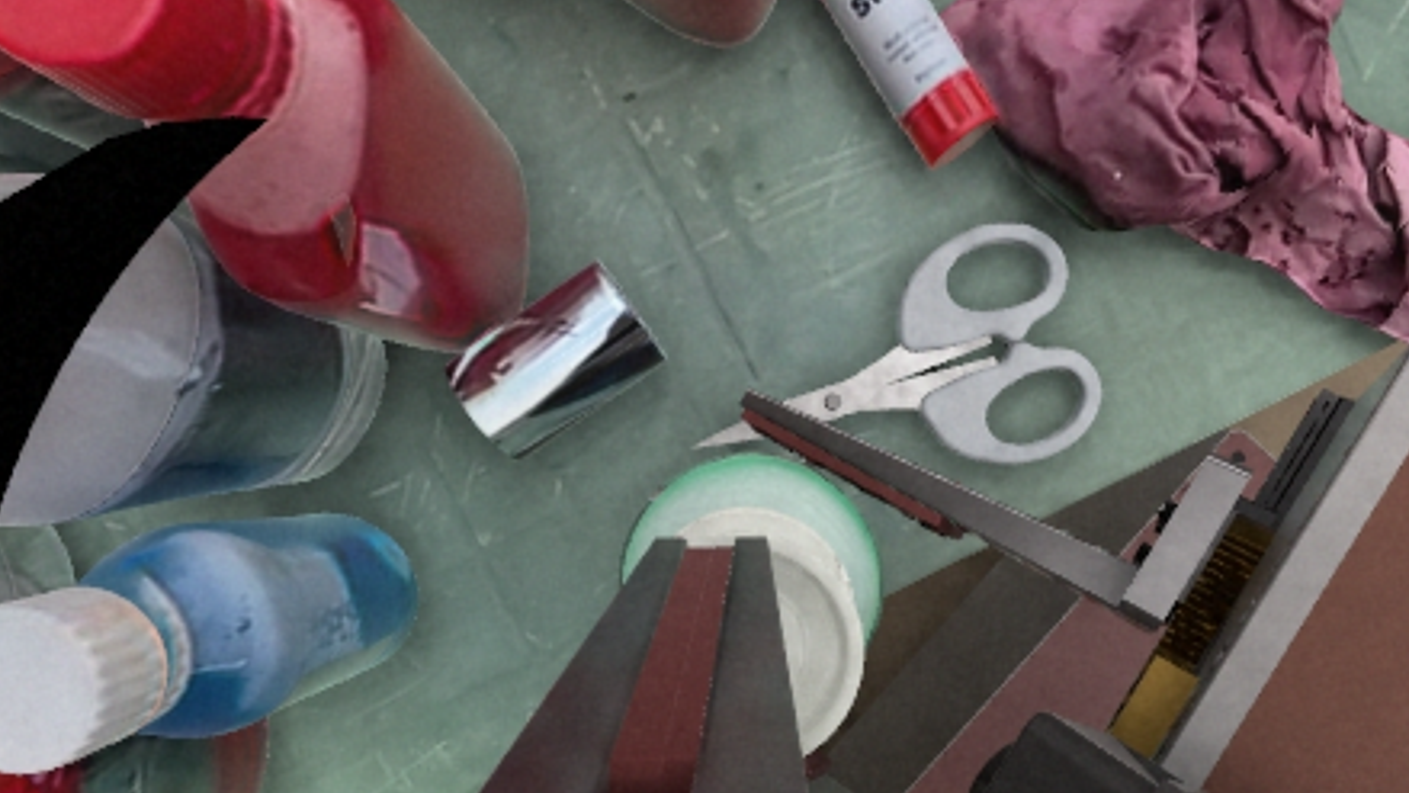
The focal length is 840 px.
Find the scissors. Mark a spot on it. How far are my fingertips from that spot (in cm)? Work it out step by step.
Where the fingertips would meet: pixel (711, 639), depth ≈ 9.1 cm
Scissors: pixel (958, 329), depth ≈ 26.5 cm
Forward = object depth - fingertip depth = 26.5 - 9.1 = 17.4 cm
Right of the fingertips ≈ 6.4 cm
Down from the fingertips ≈ -7.2 cm
Straight-line distance = sqrt(forward^2 + right^2 + down^2) = sqrt(17.4^2 + 6.4^2 + (-7.2)^2) = 19.9 cm
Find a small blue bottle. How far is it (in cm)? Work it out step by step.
Pixel: (264, 605)
Opposite edges: (219, 520), (298, 702)
Apparent size = sqrt((298 - 219)^2 + (702 - 520)^2) = 198 px
Real size ≈ 5.0 cm
Distance = focal length * real size / apparent size = 840 * 5.0 / 198 = 21.2 cm
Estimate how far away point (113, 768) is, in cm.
21.4
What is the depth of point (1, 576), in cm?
24.8
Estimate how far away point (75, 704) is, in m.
0.157
